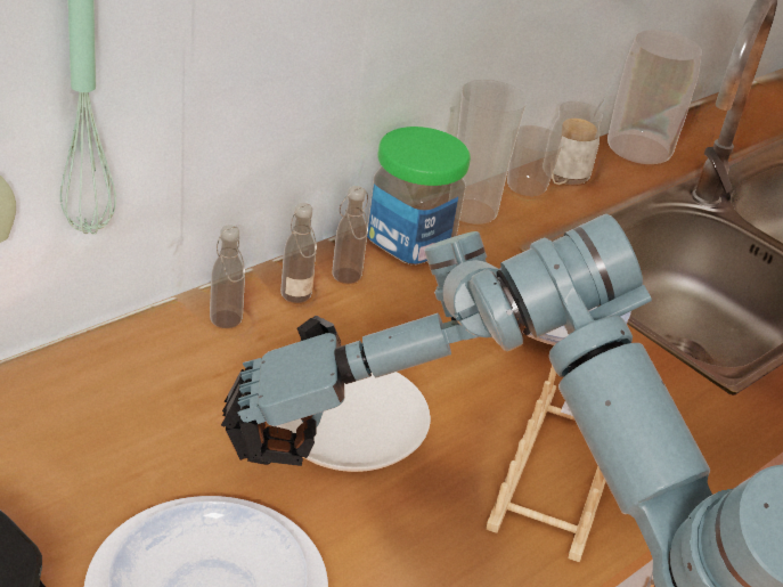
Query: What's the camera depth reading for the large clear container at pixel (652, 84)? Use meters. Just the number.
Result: 2.07
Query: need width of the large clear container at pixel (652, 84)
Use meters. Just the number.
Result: 0.13
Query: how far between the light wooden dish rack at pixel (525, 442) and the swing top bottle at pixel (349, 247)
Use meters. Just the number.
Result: 0.44
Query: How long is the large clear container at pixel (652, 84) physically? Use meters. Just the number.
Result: 0.24
